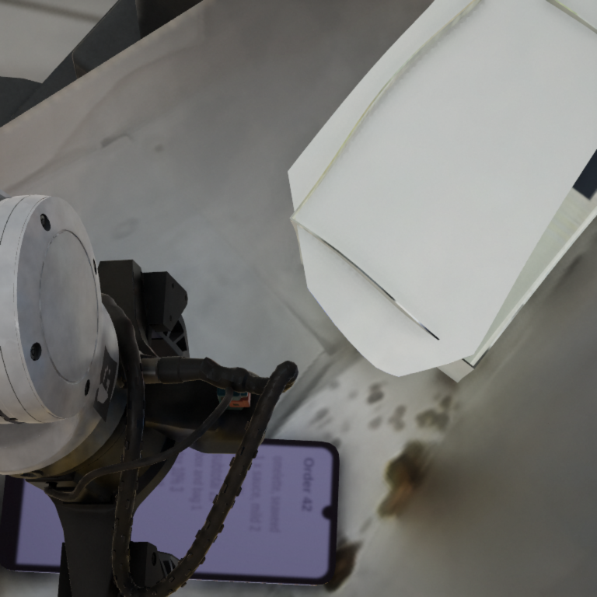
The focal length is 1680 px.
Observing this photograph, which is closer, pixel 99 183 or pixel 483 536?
pixel 483 536

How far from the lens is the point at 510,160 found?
84.8 cm

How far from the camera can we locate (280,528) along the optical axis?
845 mm

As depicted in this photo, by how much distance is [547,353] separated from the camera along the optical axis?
0.883m

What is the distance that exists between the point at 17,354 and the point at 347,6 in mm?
465

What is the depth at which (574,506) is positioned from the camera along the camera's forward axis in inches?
33.80

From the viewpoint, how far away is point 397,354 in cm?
81.5

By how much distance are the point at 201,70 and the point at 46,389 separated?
416 millimetres

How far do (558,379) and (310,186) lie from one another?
6.66 inches

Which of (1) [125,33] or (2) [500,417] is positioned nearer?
(2) [500,417]

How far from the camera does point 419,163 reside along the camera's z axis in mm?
845

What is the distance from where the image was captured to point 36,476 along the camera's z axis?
644mm

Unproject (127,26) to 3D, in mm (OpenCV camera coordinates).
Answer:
(-175, -278, 1712)

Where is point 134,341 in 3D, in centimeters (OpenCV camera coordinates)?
(-6.3, 1.7, 64.3)

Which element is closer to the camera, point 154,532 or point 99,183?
point 154,532

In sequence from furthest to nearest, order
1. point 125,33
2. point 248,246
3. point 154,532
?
1. point 125,33
2. point 248,246
3. point 154,532

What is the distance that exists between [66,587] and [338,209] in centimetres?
23.5

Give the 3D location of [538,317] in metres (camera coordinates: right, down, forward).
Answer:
(0.127, 0.010, 0.889)

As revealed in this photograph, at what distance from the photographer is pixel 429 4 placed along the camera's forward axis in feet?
3.101

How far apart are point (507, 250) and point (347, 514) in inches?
6.17

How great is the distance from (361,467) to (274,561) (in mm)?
67

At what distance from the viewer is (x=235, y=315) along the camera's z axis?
0.886 metres

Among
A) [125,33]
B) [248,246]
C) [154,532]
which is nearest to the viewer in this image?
[154,532]
